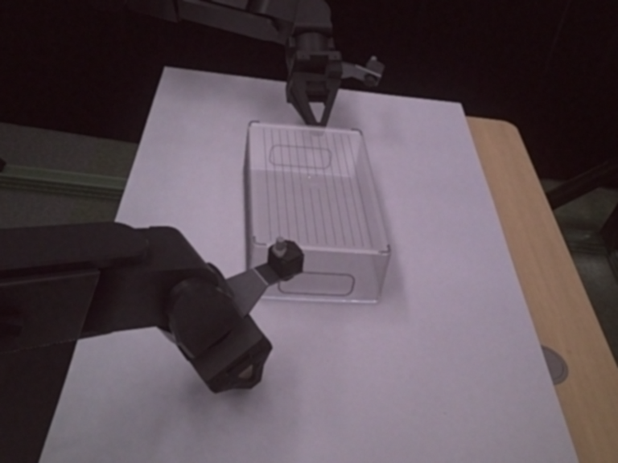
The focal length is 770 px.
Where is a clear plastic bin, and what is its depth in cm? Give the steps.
Pixel: (311, 176)
Opposite edges: (243, 209), (383, 214)
Size in the image = √((383 − 243)² + (214 − 209)²) = 140 px
Real size ≈ 16.7 cm
Depth = focal length × real size ÷ size in the image = 770 × 16.7 ÷ 140 = 91.8 cm
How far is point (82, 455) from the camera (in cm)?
68.0
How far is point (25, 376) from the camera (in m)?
1.240
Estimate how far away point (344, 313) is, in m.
0.867
